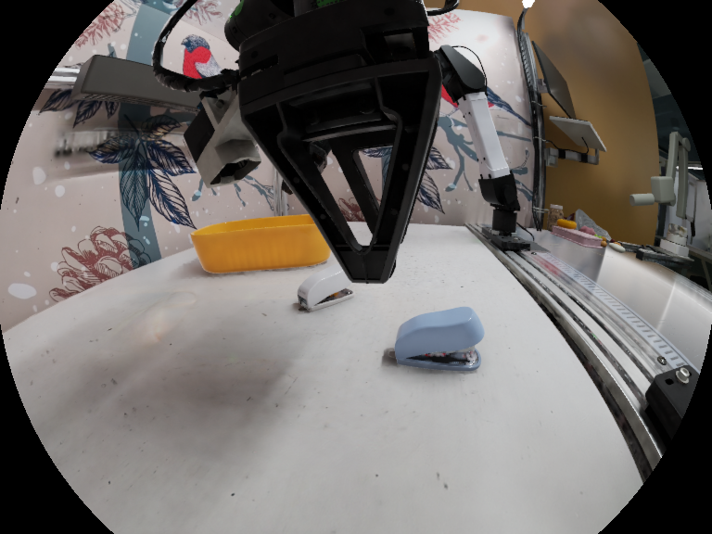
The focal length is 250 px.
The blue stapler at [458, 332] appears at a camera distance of 0.14 m.
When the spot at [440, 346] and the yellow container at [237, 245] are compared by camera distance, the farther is the yellow container at [237, 245].
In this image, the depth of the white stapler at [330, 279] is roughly 0.24 m.
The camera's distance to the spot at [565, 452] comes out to 0.07 m.
